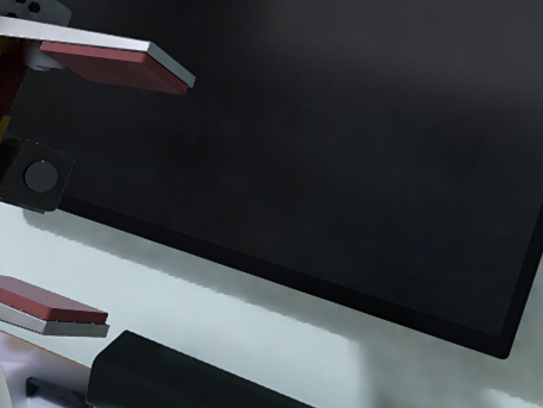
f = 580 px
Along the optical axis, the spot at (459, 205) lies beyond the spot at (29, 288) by 7.7 inches.
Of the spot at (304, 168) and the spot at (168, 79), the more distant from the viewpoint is the spot at (304, 168).
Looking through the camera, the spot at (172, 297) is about 22.2 inches away.
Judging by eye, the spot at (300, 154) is 15.8 inches from the camera.
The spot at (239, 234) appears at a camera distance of 17.5 inches.
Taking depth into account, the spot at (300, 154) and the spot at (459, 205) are 4.4 inches apart.
